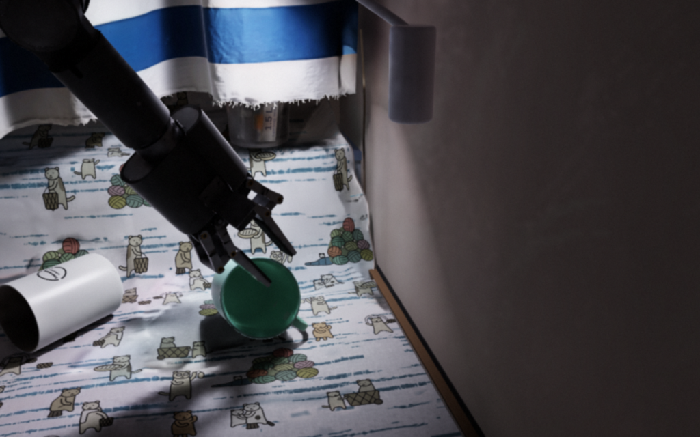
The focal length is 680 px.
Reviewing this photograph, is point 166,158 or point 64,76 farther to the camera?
point 166,158

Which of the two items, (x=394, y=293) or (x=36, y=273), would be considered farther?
(x=394, y=293)

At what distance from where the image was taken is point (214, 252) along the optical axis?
0.651 m

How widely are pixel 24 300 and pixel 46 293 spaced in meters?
0.073

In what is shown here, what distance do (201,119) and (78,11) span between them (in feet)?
0.445

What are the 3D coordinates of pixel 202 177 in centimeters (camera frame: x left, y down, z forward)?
(13.2, -3.6, 60.6)

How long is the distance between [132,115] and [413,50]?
9.97 inches

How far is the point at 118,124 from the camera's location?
0.542 meters

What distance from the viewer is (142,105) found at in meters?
0.542

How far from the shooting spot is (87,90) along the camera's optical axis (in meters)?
0.515

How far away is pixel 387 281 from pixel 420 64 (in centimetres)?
35.4

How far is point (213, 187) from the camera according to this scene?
0.614 m

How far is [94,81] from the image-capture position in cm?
51.1

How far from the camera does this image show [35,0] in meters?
0.472

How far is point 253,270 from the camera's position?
697 mm

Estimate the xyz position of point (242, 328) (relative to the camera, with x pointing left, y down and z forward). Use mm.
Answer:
(116, 119, 729)

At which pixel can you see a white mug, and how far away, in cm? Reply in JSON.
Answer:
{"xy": [80, 282], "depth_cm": 75.3}

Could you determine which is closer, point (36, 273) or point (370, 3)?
point (370, 3)
